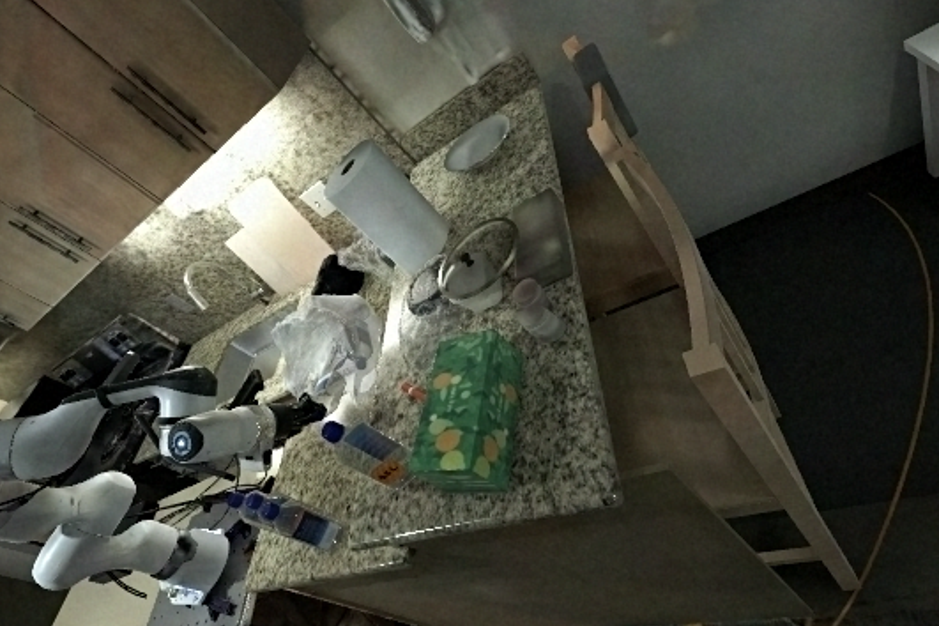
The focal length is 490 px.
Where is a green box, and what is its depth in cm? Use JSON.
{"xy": [485, 428], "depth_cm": 69.1}
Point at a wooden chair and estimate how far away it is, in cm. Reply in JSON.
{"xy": [676, 356], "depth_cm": 99.4}
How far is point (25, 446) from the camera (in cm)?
82.7
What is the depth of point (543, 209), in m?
0.94
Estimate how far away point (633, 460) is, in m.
0.93
